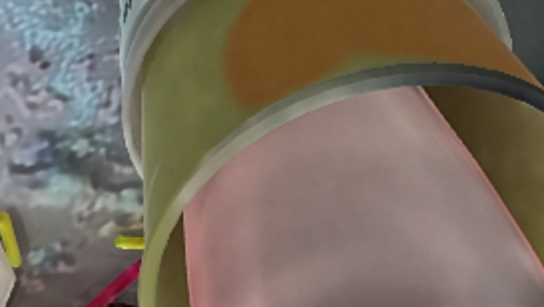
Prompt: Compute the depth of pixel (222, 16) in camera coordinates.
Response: 20.4 centimetres

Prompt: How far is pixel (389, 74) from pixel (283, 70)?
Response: 1.9 centimetres

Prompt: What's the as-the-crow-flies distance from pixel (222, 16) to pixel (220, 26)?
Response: 0.3 centimetres

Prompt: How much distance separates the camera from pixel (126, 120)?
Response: 22.9 centimetres

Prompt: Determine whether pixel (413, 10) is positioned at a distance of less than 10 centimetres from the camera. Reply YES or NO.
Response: NO

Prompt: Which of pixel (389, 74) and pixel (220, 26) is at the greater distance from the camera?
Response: pixel (220, 26)

